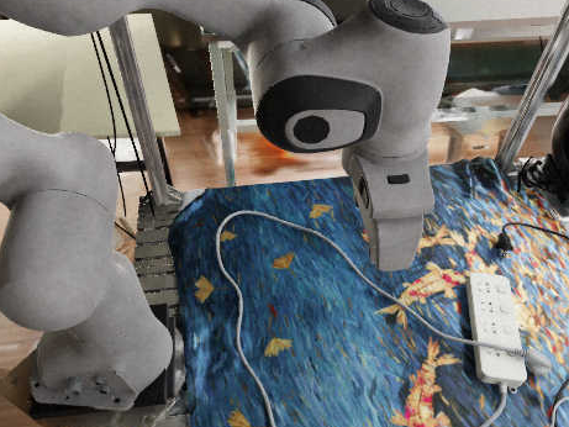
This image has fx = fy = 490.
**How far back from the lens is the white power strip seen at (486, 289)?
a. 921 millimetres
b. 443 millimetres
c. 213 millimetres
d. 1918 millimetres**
a. 921 millimetres

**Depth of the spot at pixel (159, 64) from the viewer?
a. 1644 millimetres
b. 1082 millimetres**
a. 1644 millimetres

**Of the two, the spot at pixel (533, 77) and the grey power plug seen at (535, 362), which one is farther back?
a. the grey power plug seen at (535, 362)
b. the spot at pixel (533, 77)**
b. the spot at pixel (533, 77)

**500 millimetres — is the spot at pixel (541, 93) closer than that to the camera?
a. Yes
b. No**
b. No

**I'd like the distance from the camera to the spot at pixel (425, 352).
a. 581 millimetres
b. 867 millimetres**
b. 867 millimetres

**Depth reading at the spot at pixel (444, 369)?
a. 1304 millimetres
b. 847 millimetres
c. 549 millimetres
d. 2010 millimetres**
b. 847 millimetres

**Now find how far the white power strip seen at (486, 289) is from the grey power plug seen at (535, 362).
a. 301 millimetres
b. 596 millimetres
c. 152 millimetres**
c. 152 millimetres

